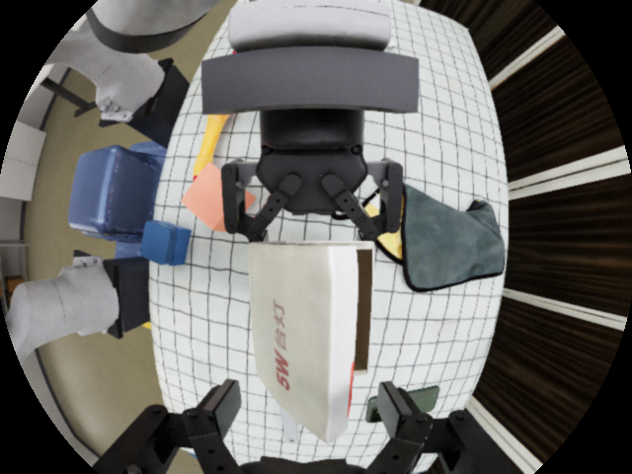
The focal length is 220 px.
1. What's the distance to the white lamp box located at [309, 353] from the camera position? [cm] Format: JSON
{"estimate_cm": 8.5}
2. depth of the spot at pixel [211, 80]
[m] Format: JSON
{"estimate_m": 0.068}
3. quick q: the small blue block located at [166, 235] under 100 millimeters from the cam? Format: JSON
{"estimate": false}
